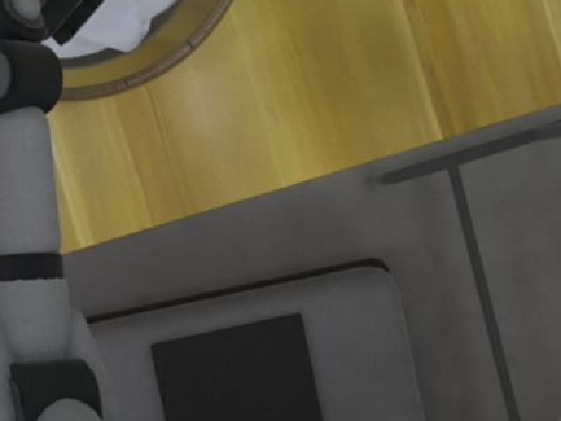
Operator: What's the depth to the point at column 526, row 242?
Robot: 2.82 m
Operator: i need the depth for the point at column 319, row 398
Robot: 2.59 m
Operator: What's the distance to the point at column 275, row 294 from the camera position?
Robot: 2.60 m
Operator: Please tell me the depth of the point at column 547, row 267 as seen from the camera.
Robot: 2.82 m
Operator: How far into the scene is the point at column 288, row 211, counting from the camera?
Robot: 2.78 m
